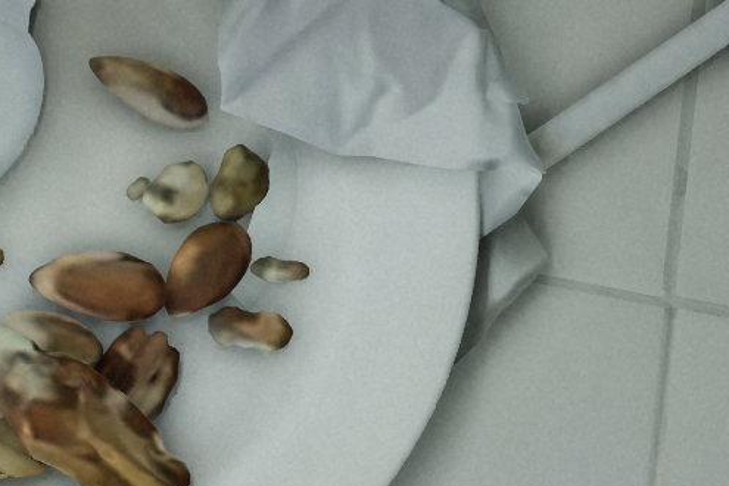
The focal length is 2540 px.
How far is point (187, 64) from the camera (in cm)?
51.7
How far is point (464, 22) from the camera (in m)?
0.49
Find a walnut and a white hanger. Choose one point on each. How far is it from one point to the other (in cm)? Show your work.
Walnut: at (92, 413), depth ≈ 47.3 cm
White hanger: at (642, 81), depth ≈ 53.2 cm
Gap across the image ≈ 13.0 cm
Depth gap = 53.2 - 47.3 = 5.9 cm
Distance = √(gap across the image² + depth gap²) = √(13.0² + 5.9²) = 14.3 cm
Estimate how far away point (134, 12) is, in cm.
52.0
